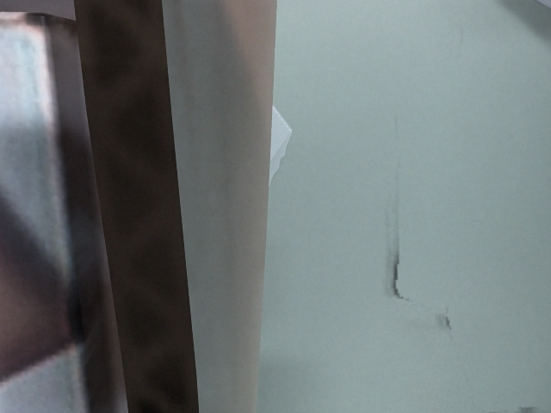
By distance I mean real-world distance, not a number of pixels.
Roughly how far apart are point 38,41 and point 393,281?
260 millimetres

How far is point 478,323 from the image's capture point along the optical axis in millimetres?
301

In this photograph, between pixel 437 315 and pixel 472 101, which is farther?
pixel 437 315

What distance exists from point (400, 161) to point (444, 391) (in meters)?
0.15

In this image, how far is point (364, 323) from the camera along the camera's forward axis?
301 mm

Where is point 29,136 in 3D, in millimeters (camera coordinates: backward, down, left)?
(-69, -10, 34)

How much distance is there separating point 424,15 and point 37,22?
0.24 m

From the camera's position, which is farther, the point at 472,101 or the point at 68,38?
the point at 472,101

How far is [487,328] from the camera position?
0.30 meters

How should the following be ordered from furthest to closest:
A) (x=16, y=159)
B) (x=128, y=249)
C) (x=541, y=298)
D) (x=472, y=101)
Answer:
(x=541, y=298), (x=472, y=101), (x=16, y=159), (x=128, y=249)

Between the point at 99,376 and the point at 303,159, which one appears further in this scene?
the point at 303,159

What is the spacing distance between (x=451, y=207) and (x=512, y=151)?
4.5 centimetres

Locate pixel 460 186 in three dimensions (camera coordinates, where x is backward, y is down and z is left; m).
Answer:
(-0.284, -0.011, -0.104)

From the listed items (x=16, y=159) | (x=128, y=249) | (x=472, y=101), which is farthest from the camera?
(x=472, y=101)

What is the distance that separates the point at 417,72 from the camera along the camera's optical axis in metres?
0.27

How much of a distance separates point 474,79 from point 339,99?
0.241ft

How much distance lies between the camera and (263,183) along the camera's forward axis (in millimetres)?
68

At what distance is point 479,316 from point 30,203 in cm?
28.5

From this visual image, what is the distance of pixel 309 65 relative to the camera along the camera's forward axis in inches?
10.64

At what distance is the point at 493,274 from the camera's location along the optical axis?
0.29 m

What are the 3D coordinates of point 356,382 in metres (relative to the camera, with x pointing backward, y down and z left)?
(-0.309, 0.108, -0.050)

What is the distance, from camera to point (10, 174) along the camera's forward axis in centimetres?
7.0

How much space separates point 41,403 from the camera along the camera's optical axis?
0.08 m
